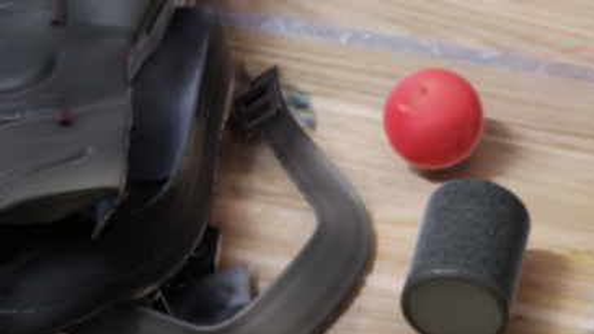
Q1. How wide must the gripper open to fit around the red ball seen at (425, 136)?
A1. Close to 0.08 meters.

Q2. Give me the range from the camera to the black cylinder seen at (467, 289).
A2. About 1.92 meters.

